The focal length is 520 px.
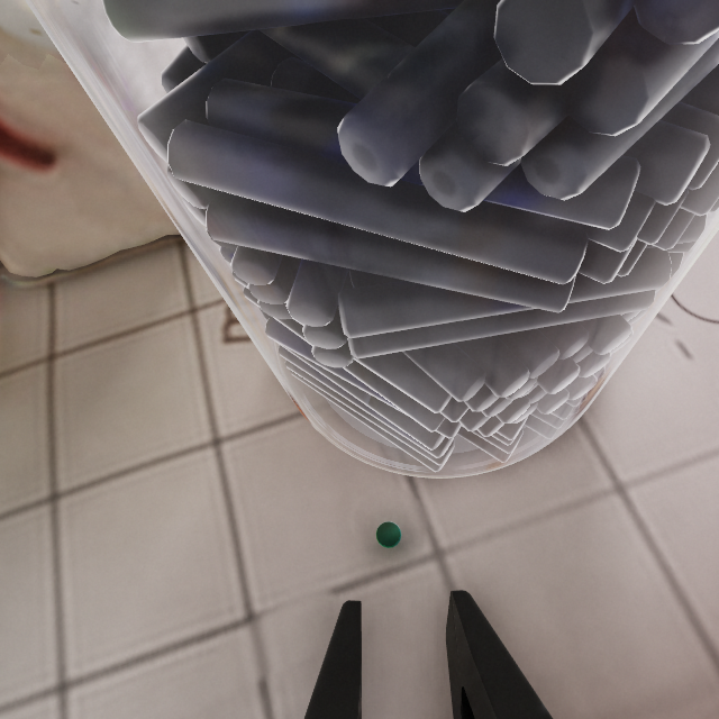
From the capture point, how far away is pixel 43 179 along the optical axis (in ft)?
0.50

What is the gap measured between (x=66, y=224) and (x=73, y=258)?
0.02 meters

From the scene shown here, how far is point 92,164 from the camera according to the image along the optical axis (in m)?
0.15

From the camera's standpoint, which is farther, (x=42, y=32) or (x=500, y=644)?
(x=42, y=32)

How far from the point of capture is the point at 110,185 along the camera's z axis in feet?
0.53

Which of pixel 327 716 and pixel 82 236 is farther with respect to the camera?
pixel 82 236

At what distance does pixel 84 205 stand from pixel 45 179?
13 mm

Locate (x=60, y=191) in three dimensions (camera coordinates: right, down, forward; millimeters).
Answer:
(-91, -51, 158)

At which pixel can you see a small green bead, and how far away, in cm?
(383, 531), 13.0 cm

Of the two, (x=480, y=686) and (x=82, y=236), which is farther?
(x=82, y=236)

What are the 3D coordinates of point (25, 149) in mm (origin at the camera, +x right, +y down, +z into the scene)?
(-92, -58, 143)

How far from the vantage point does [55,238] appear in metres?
0.17

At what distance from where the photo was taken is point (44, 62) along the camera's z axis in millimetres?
131

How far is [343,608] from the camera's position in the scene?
0.10 m

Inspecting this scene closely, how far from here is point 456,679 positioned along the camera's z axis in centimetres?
9.1

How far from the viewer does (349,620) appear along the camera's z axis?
0.09 meters

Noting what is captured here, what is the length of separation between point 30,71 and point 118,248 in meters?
0.06
